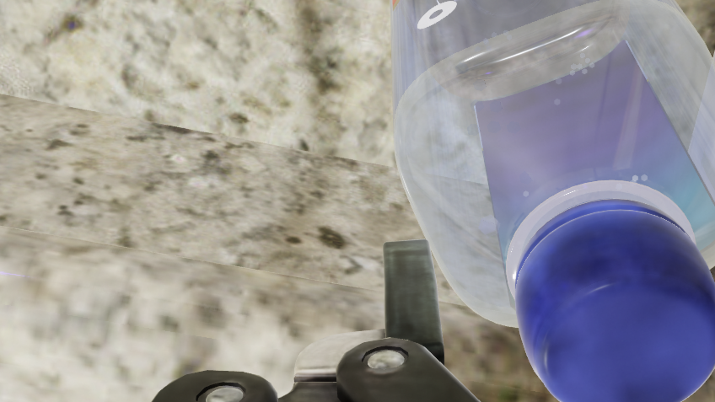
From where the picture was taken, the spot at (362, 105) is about 33.0 cm away.
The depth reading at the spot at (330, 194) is 31.8 cm.
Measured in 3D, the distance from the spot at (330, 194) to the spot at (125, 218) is 6.5 cm.
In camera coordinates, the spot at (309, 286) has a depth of 25.4 cm.
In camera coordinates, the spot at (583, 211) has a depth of 16.0 cm.
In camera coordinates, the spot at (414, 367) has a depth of 11.7 cm.
